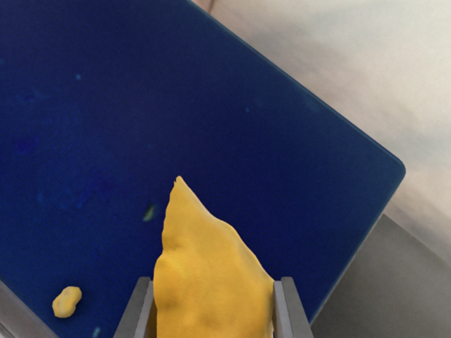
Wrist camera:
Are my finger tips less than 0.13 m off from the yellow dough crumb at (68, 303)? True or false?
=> True.
